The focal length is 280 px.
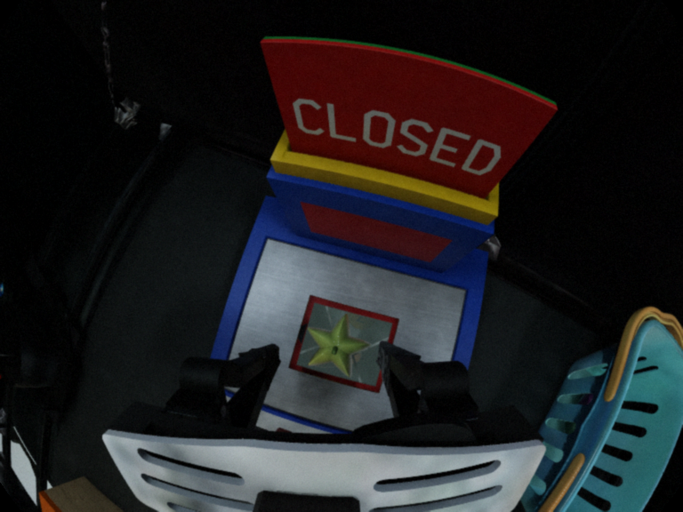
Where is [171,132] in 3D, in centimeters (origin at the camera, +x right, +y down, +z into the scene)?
(-25.7, -18.8, 34.5)

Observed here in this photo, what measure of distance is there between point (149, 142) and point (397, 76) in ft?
1.522

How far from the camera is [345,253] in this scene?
227mm

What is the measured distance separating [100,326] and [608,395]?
0.577m

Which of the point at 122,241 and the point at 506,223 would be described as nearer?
the point at 506,223

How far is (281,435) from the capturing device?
0.256 ft

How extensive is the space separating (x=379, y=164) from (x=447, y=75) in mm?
61

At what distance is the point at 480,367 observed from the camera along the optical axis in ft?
0.860

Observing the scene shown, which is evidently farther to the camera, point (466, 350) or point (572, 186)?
point (466, 350)

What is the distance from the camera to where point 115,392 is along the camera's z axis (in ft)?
0.850

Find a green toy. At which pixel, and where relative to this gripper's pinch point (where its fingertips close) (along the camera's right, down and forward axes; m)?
(342, 346), offset (0.009, -0.002, 0.005)

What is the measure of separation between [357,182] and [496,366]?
0.260 m

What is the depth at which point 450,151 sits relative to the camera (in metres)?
0.103

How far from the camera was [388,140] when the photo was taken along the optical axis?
10.9cm

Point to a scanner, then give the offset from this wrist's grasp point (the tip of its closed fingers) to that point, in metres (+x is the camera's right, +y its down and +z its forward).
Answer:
(332, 204), offset (0.003, -0.091, -0.020)

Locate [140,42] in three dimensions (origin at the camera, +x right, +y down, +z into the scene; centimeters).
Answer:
(-22.8, -24.4, 19.7)

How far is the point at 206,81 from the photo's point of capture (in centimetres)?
23.9

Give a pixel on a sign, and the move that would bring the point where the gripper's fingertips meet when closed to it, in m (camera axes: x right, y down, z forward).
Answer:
(418, 96), offset (0.034, -0.116, -0.094)

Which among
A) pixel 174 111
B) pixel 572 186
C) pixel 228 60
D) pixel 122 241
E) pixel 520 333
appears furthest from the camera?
pixel 174 111

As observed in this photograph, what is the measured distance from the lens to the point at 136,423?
0.229ft
